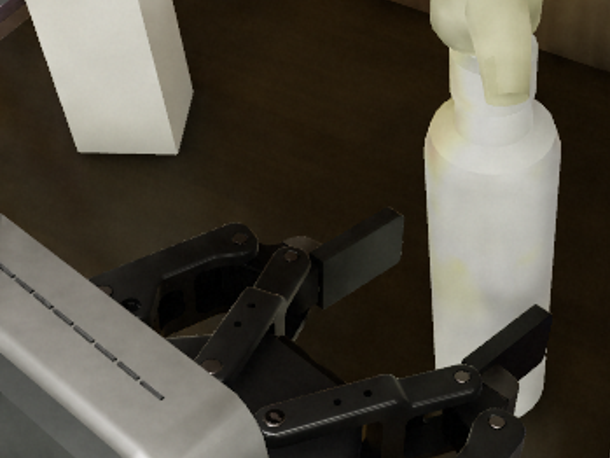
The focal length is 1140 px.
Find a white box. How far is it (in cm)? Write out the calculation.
Position in the image: (140, 107)
Endpoints: (51, 72), (181, 42)
Apparent size = √((181 - 51)² + (72 - 42)²) = 133 px
Physical size ≈ 6.2 cm
Distance = focal length × physical size / apparent size = 1140 × 6.2 / 133 = 53.1 cm
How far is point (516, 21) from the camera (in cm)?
28.8
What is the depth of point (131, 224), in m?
0.500
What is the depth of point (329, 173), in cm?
51.7
